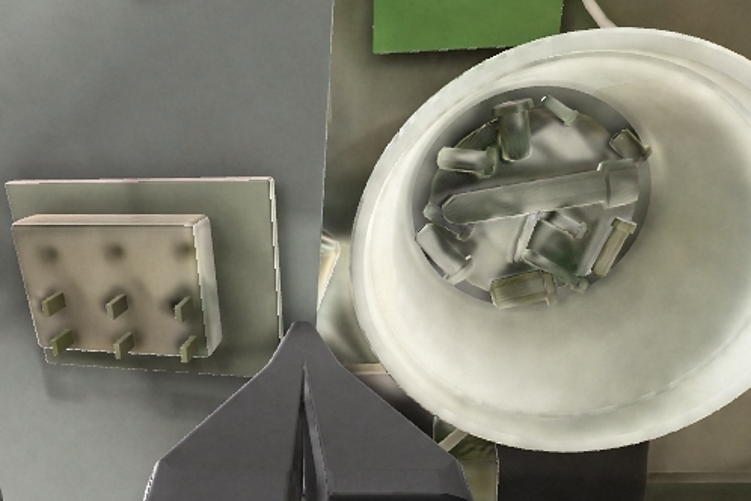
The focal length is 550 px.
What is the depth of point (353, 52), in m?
0.210
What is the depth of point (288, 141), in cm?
12.8
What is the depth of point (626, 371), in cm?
18.3
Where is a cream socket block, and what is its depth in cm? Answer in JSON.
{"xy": [100, 288], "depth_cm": 13.7}
